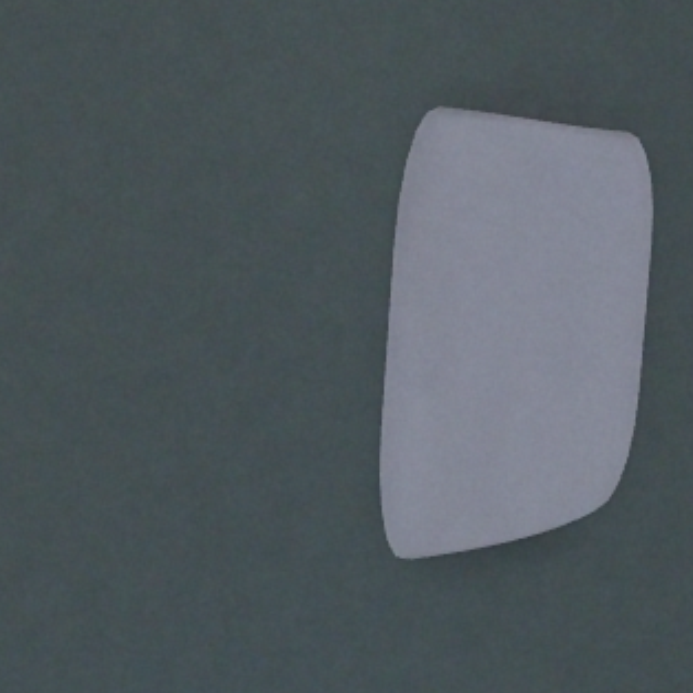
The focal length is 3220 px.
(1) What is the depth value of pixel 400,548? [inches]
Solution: 12.5 in
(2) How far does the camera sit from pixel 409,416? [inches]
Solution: 12.3 in
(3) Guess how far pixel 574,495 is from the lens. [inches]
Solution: 13.2 in
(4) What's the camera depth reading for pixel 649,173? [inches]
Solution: 13.3 in
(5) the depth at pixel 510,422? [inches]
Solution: 12.7 in
